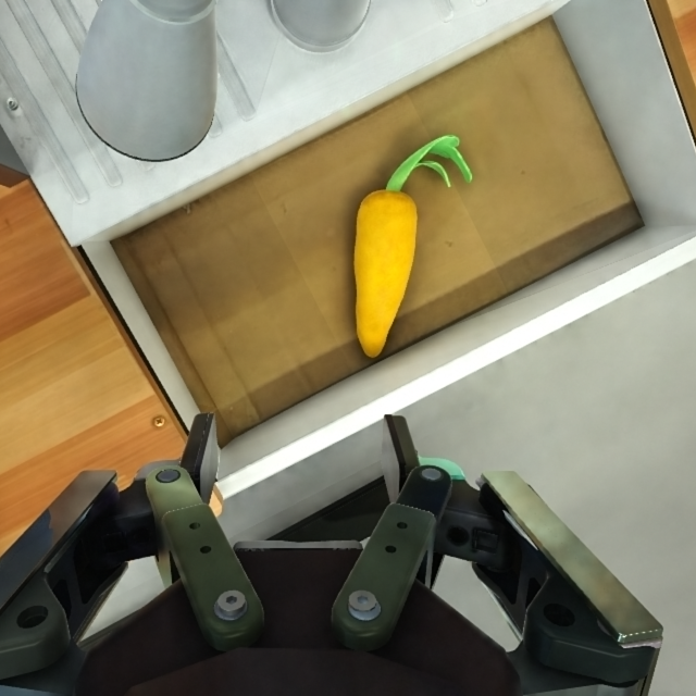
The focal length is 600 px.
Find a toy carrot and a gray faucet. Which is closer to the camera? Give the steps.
Toy carrot: at (390, 261), depth ≈ 36.6 cm
Gray faucet: at (169, 52), depth ≈ 13.1 cm
Compare the depths: 13.1 < 36.6
Answer: gray faucet
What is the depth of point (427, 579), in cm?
14.8
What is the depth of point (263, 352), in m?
0.403
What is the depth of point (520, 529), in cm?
14.5
